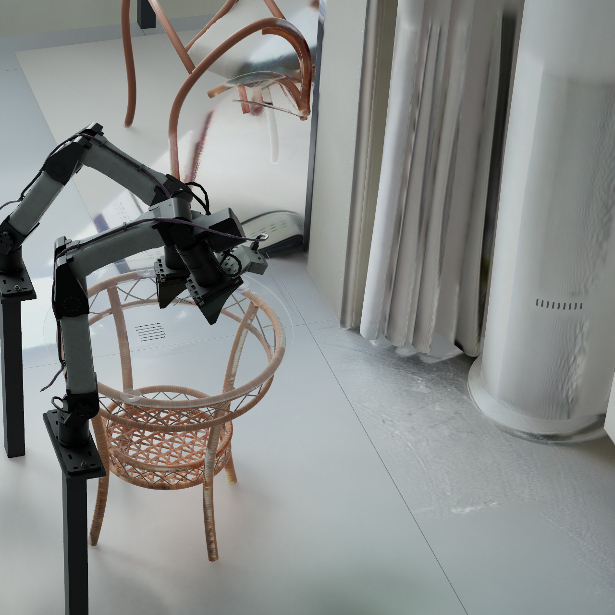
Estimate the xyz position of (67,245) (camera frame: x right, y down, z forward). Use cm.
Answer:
(-45.2, -11.6, 378.0)

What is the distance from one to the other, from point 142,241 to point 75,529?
0.733 meters

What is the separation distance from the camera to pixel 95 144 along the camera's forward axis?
4.198 m

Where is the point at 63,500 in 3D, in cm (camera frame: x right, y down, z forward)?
(-50.3, 39.8, 414.2)

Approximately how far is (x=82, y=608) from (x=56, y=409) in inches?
18.75

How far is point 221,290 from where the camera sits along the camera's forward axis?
3.852m

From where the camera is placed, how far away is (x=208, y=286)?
151.23 inches

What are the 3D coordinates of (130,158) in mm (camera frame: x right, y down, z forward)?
(-371, -313, 4215)

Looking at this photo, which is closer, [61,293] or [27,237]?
[61,293]

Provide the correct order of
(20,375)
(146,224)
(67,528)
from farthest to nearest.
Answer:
(20,375) > (67,528) > (146,224)

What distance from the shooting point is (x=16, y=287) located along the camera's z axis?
443.3 cm

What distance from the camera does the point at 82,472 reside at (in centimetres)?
396.7

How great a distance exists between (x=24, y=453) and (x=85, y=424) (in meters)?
0.857

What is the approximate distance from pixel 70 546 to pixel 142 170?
798mm

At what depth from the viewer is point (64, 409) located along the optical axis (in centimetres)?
399.9

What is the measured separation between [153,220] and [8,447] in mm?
1233

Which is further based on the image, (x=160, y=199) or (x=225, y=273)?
(x=160, y=199)

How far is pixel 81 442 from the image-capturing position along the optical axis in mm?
4016

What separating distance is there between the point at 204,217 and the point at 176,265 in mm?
497

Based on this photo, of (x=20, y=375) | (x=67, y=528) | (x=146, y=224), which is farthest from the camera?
(x=20, y=375)

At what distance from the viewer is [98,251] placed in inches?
147.67

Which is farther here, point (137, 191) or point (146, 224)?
point (137, 191)

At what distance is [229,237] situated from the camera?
377.2cm
